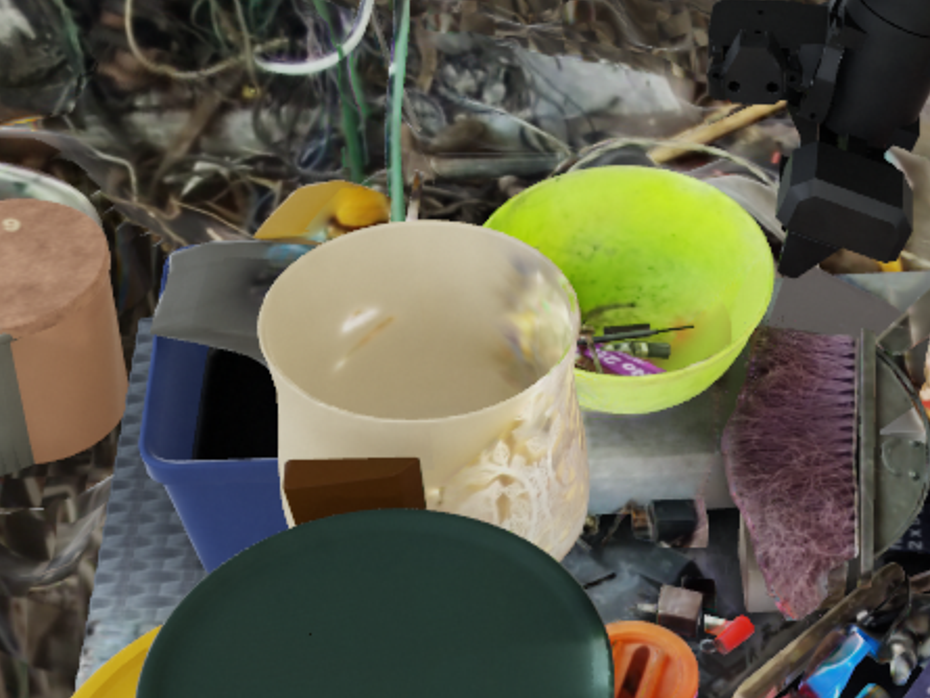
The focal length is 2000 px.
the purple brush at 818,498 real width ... 7.4 centimeters
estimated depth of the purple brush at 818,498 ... 110.9 centimeters
